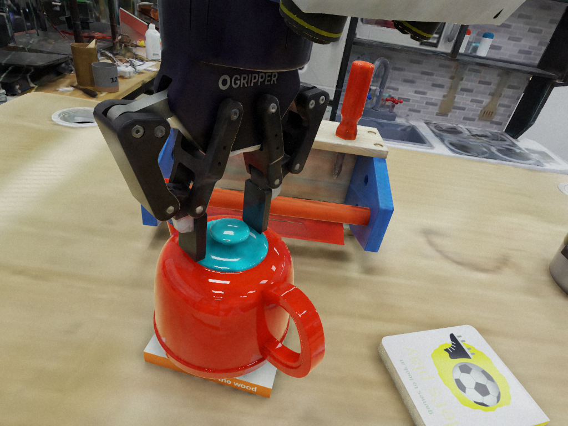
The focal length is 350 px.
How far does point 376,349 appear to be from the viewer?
311 millimetres

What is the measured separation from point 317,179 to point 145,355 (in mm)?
295

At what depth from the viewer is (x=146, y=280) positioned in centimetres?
33.8

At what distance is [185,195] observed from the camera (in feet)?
0.635

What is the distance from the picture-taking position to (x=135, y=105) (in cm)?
15.7

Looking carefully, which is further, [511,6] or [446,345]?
[446,345]

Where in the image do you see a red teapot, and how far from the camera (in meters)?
(234,305), 0.219 meters

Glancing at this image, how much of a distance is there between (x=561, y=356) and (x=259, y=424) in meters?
0.295

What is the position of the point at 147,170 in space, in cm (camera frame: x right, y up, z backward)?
(-6.3, 2.0, -16.2)

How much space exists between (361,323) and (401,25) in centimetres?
26.5

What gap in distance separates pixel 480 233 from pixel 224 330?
1.375ft

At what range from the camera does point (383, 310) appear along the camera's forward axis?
350 mm

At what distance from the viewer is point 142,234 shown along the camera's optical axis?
0.391m

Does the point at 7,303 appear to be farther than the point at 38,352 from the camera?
Yes

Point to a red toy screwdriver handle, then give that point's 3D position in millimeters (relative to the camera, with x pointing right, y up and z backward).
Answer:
[356, 77], at (73, 136, -354)

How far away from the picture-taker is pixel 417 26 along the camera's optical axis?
0.136 meters

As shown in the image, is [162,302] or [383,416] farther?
[383,416]

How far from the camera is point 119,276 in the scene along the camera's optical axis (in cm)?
33.7

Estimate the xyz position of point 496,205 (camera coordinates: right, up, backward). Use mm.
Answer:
(346, 12, -574)

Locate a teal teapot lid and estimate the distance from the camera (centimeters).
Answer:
[236,246], 24.3 centimeters
